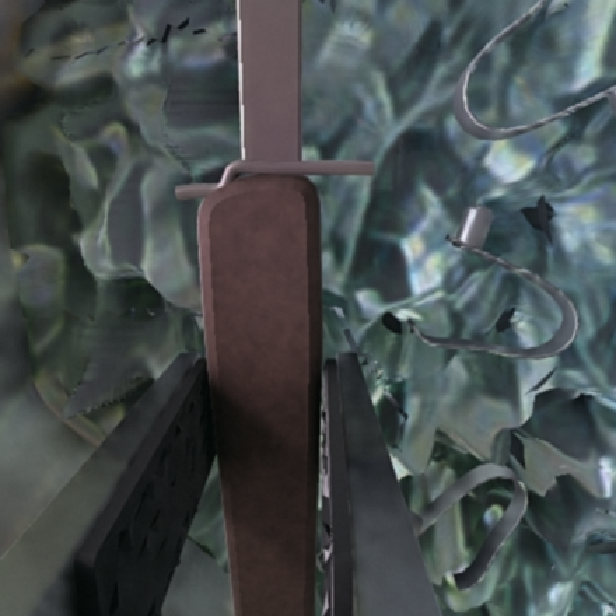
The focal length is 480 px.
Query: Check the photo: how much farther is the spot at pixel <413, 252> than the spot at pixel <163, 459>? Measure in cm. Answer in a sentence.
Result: The spot at pixel <413, 252> is 3.2 cm farther back.
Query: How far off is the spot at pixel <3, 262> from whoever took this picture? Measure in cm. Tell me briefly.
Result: Approximately 11.1 cm.
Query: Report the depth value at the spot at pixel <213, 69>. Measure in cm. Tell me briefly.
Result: Roughly 10.0 cm from the viewpoint.
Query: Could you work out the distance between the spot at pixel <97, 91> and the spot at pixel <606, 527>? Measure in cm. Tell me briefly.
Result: Around 16.5 cm.
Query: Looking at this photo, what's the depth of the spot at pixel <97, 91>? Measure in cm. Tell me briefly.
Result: 11.0 cm.
